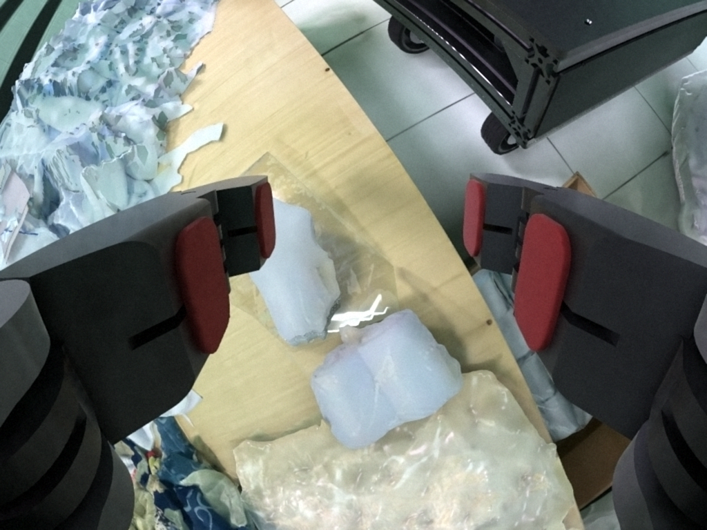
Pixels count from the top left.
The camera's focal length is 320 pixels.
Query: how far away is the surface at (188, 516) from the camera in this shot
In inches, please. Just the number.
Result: 10.4
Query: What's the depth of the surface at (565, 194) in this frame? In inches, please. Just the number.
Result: 3.5
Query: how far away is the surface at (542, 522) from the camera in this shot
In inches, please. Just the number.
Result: 6.3
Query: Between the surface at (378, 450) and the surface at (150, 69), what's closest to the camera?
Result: surface at (378, 450)
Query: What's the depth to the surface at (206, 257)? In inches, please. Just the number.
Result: 3.1
